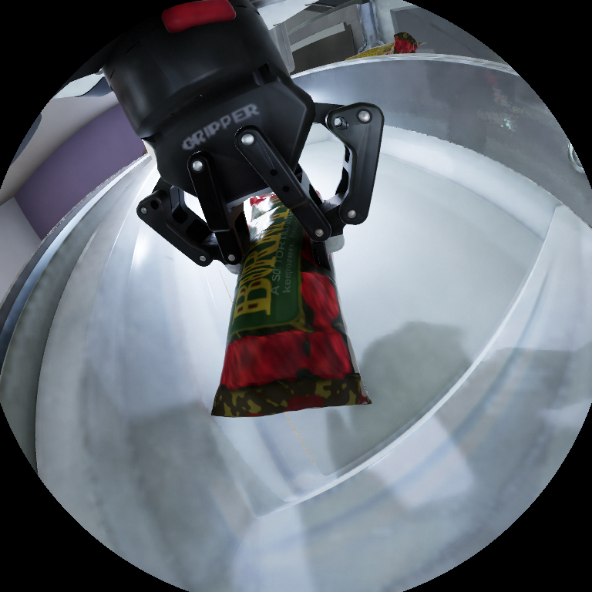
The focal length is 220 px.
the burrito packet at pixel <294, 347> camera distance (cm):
9.5
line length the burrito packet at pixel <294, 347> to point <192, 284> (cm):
13.3
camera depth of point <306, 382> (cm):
9.4
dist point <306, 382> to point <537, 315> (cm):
13.3
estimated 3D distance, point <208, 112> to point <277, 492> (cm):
18.9
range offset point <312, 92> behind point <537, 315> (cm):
9.1
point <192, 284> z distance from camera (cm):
18.4
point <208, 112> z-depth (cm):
6.3
